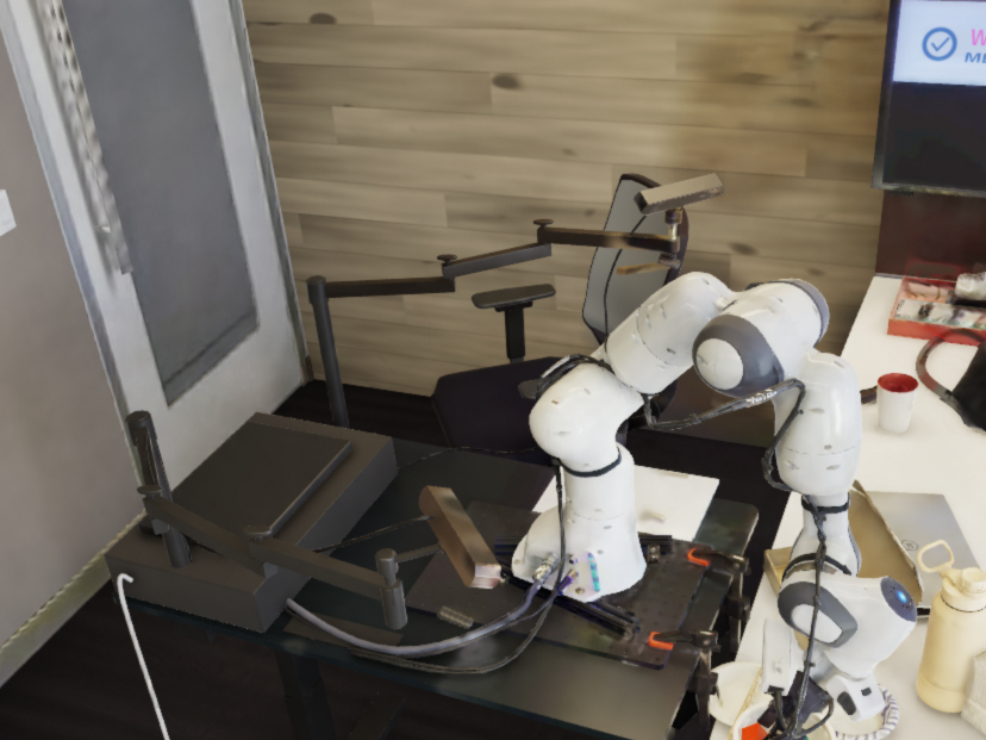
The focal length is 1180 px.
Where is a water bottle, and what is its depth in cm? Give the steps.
Pixel: (934, 682)
Endpoints: (924, 646), (974, 657)
Span in the image = √((974 − 924)² + (657 − 646)²) = 51 px
Actual span ≈ 7.6 cm
Depth = focal length × actual span / span in the image = 1180 × 7.6 / 51 = 175.8 cm
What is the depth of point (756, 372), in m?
1.457
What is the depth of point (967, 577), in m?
1.781
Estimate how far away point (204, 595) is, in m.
1.990
